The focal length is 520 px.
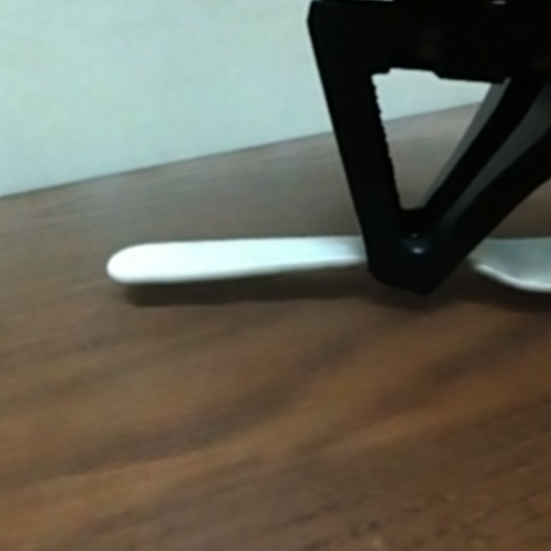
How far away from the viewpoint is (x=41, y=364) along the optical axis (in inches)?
5.64

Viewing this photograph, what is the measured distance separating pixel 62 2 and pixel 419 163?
0.928 feet

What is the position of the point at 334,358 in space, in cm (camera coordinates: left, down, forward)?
(-1.3, 1.9, 14.0)

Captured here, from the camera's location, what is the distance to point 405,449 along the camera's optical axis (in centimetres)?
11.1

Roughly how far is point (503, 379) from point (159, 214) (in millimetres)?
194

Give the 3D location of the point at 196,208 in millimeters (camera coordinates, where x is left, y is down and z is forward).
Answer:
(45, -38, 282)

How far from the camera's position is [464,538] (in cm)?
9.4

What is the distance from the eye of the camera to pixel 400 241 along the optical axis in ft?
0.46

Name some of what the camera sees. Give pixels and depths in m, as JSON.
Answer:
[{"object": "white fork", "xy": [532, 256], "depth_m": 0.162}]

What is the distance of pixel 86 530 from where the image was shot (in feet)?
0.31

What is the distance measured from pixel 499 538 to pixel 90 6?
401 millimetres

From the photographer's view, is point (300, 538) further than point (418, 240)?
No

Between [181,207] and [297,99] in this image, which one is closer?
[181,207]

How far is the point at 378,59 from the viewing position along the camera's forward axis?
4.22 inches

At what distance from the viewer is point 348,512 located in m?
0.10

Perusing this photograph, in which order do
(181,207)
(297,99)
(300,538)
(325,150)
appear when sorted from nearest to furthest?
(300,538) < (181,207) < (325,150) < (297,99)

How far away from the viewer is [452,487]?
0.338 ft

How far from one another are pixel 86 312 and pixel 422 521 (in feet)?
0.39
